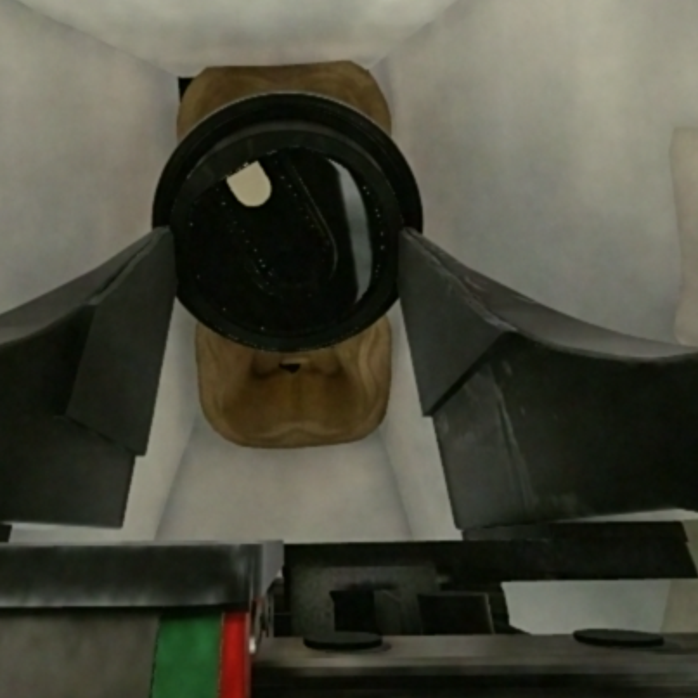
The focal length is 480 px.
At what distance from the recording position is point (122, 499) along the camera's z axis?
0.120m

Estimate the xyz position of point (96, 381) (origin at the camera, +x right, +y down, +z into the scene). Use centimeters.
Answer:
(-5.0, 0.4, 9.1)

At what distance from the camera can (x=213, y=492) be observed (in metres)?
0.257

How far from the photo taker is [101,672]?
3.0cm

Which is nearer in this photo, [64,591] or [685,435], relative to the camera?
[64,591]

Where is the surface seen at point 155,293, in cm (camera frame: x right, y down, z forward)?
(-5.3, -1.7, 12.2)

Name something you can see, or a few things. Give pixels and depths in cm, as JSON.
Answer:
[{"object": "black cup lid", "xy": [316, 149], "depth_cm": 12.4}]

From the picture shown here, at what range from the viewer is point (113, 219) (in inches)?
6.47

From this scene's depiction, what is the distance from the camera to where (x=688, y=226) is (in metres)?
0.072

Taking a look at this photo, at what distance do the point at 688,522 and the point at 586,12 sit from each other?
8.6 centimetres

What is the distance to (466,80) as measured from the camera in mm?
121

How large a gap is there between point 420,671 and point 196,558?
0.64 inches

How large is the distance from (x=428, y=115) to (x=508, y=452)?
0.122 meters

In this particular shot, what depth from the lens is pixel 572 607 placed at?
0.133 metres

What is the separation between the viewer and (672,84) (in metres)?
0.064

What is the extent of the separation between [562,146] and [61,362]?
101 millimetres
